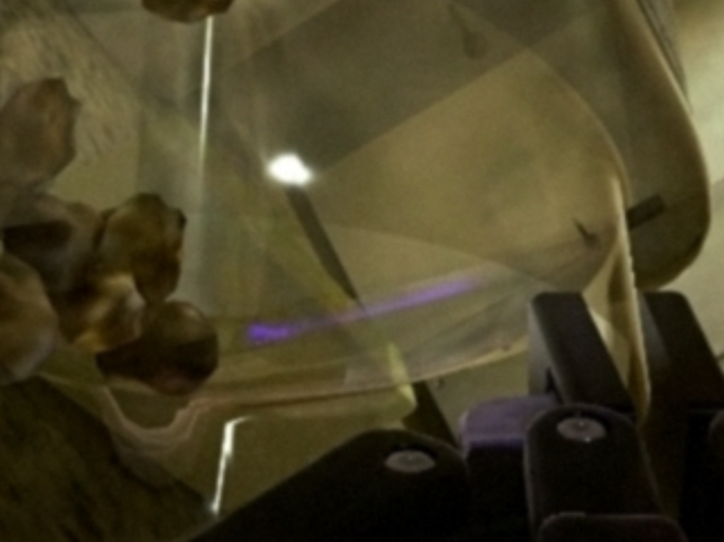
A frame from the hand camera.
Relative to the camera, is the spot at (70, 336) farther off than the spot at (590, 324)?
yes
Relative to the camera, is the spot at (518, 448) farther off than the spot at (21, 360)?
no
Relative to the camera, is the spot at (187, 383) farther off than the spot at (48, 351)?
yes
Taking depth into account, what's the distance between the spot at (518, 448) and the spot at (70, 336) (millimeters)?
~96 mm
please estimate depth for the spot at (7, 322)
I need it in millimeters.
~183 mm
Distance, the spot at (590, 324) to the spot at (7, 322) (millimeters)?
~85 mm
